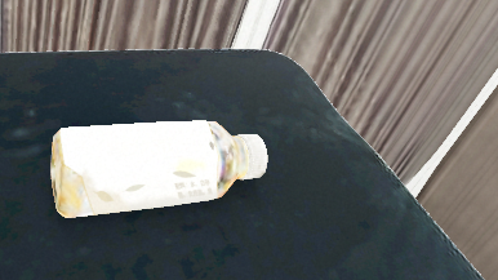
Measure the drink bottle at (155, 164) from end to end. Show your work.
Physical size ≈ 16.5 cm
Endpoints: (51, 174), (248, 156)
Size in the image = √((248 - 51)² + (174 - 156)²) = 198 px
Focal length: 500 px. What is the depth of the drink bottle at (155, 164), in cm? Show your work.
Depth = focal length × physical size / size in the image = 500 × 16.5 / 198 = 41.7 cm
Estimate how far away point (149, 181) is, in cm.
38.9
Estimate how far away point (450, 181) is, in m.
1.198
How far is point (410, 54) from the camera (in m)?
1.004
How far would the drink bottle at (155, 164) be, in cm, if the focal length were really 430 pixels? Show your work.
Depth = focal length × physical size / size in the image = 430 × 16.5 / 198 = 35.8 cm
